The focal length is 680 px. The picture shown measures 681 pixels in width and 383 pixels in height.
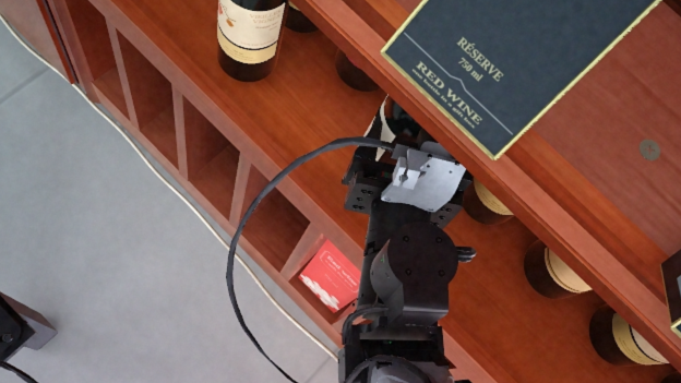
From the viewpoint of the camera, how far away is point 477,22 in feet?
1.247

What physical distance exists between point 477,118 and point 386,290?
19.4 cm

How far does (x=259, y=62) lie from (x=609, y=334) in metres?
0.497

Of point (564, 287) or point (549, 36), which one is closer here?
point (549, 36)

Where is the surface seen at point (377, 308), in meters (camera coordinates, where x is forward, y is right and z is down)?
(0.545, 0.029, 0.094)

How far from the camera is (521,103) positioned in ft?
1.259

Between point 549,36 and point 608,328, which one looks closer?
point 549,36

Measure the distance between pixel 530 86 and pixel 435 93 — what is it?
0.054m

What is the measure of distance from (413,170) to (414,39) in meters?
0.165

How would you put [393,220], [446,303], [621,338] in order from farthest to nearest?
1. [621,338]
2. [393,220]
3. [446,303]

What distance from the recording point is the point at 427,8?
0.388 metres

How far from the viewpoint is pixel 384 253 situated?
1.721 ft

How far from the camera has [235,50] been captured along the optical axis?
2.445 ft

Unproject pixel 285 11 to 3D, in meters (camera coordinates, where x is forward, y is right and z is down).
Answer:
(0.697, -0.057, -0.186)

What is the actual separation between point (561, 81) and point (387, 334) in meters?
0.287

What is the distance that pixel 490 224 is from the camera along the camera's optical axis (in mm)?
812

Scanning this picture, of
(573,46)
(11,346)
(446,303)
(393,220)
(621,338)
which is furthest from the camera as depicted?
(621,338)

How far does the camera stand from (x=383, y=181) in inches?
24.10

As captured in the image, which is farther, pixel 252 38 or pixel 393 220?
pixel 252 38

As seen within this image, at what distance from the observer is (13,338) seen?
65.7 cm

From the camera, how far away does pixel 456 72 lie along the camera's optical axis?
0.392 m

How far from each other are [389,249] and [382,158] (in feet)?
0.691

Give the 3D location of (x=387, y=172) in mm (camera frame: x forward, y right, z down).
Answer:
(616, 43, -17)
